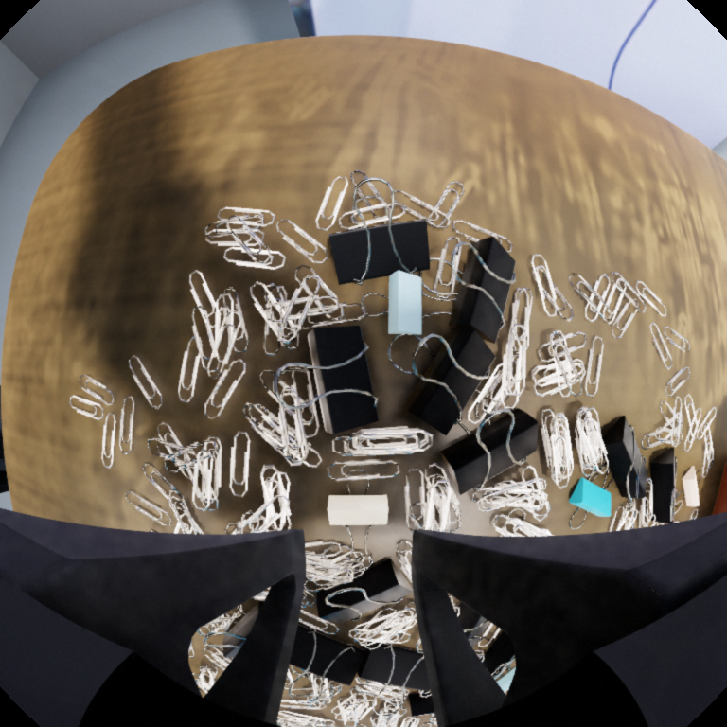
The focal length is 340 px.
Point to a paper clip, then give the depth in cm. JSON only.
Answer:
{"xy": [353, 464], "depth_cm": 10.9}

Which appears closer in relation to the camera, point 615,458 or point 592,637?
point 592,637

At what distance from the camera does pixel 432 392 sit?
9.9 centimetres

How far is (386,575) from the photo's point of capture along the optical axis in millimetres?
100

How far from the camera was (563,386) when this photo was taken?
0.105 m

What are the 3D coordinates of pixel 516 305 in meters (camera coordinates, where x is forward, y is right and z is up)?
(0.110, 0.054, 0.021)

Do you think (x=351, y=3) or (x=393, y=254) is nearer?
(x=393, y=254)

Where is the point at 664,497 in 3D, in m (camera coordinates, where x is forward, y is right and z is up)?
(0.100, 0.137, -0.061)

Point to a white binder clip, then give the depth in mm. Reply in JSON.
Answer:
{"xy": [349, 504], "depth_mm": 104}

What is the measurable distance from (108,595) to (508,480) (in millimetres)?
116

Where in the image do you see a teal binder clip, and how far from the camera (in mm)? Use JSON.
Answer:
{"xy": [588, 491], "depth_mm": 104}

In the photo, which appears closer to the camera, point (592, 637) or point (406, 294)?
point (592, 637)

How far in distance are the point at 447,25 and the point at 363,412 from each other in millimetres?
718

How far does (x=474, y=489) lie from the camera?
10.6 cm

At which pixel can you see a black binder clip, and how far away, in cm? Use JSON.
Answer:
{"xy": [306, 653], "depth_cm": 9.7}

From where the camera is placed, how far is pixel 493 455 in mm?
99

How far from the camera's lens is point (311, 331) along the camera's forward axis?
3.99 inches

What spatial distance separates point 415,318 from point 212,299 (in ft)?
0.237

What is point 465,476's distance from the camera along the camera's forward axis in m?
0.101

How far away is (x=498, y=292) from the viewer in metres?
0.106

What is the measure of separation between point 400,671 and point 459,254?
0.168m
